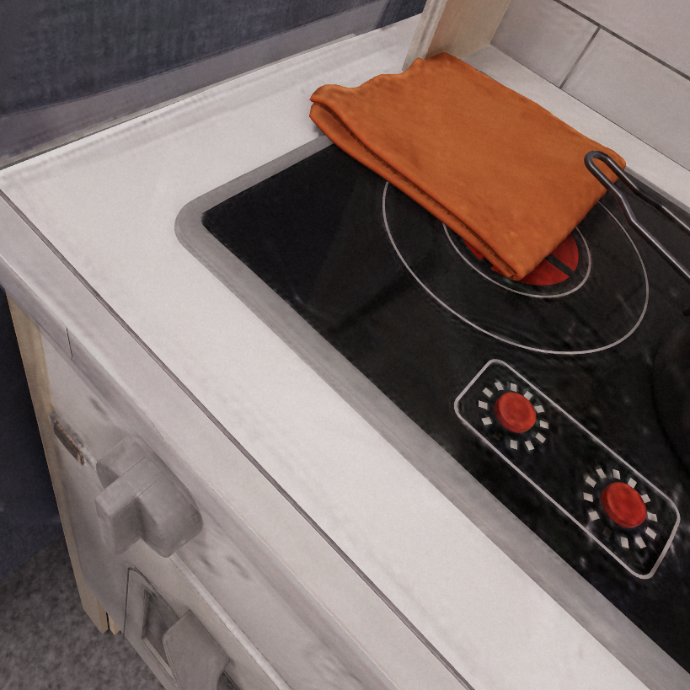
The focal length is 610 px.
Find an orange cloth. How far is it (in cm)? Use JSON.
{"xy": [511, 152], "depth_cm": 25.8}
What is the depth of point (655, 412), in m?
0.19
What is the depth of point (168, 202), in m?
0.21
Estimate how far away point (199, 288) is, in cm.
19.0
